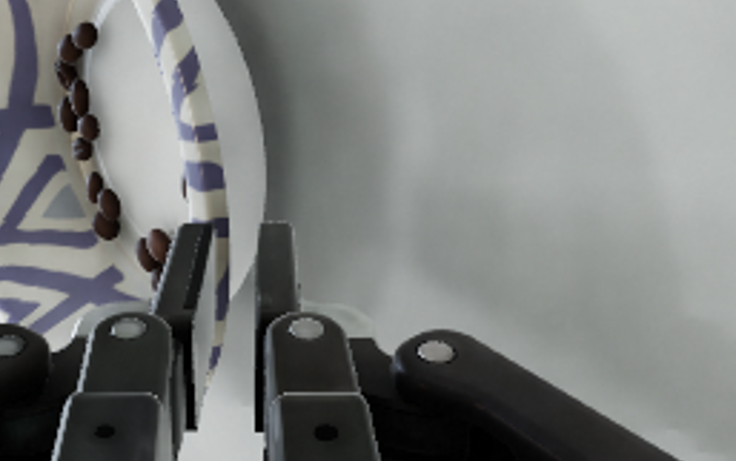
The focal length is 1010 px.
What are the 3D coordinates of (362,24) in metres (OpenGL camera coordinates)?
(-0.001, 0.041, -0.201)

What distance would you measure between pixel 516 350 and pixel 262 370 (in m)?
0.058

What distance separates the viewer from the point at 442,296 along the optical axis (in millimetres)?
206

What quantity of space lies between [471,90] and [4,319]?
0.555 feet

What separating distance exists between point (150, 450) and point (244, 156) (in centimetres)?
11.3

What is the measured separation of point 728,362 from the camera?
0.164m

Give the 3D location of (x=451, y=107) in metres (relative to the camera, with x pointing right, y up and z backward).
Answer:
(0.015, 0.023, -0.190)

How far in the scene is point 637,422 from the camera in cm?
18.0

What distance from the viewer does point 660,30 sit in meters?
0.156

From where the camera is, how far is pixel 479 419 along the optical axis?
13.6 centimetres

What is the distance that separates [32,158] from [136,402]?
19.7 centimetres

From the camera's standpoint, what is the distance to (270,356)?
142mm

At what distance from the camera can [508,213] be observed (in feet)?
0.615

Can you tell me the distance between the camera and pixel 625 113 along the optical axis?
164mm

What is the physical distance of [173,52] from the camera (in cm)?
18.7

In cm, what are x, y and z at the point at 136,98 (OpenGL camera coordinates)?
(-6.3, 3.6, -27.0)
